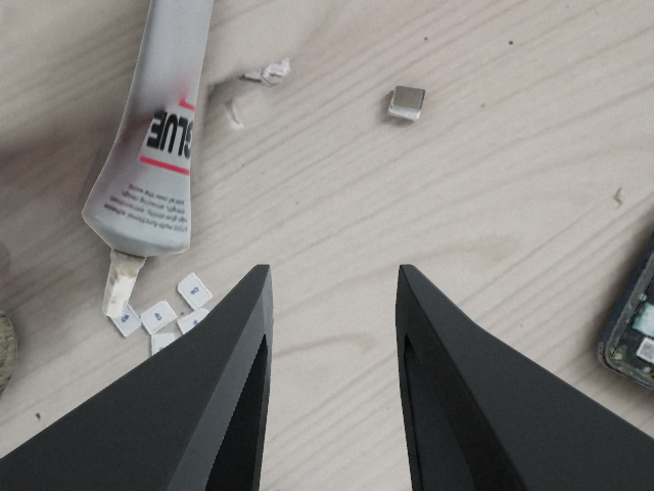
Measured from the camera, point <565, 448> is 6 cm away.
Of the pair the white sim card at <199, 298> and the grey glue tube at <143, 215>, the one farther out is the white sim card.
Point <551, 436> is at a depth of 6 cm.
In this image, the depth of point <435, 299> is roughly 10 cm.
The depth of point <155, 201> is 20 cm.
